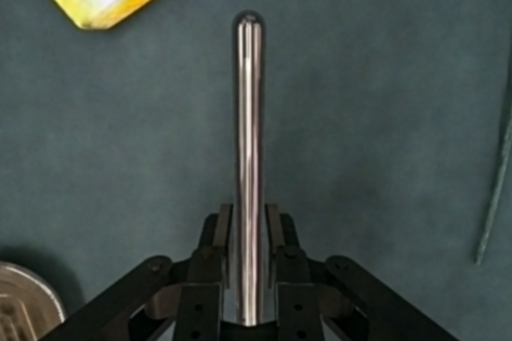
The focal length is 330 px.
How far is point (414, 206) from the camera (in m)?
0.197
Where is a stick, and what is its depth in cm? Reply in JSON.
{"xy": [245, 97], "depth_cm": 13.8}
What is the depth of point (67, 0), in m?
0.141
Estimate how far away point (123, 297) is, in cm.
10.6
